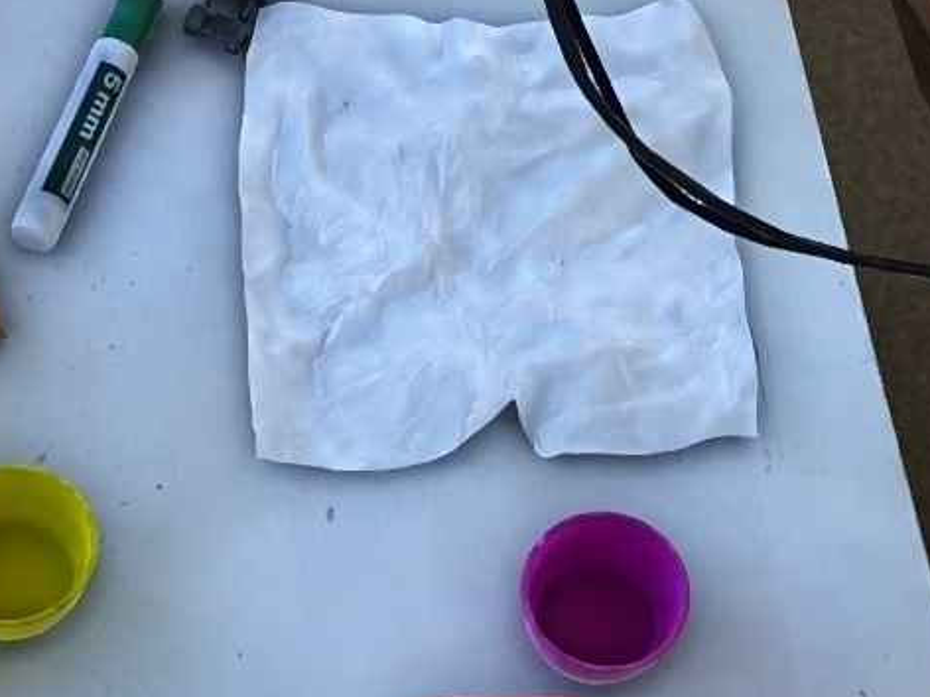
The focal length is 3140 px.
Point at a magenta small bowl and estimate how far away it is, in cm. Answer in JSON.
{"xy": [621, 593], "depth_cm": 113.7}
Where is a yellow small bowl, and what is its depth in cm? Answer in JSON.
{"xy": [20, 540], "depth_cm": 111.7}
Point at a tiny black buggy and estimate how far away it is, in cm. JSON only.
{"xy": [235, 2], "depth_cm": 124.3}
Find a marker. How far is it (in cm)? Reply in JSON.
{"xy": [62, 172], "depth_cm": 118.4}
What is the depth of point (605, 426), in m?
1.164
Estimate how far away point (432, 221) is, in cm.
120.2
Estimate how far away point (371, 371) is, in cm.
116.6
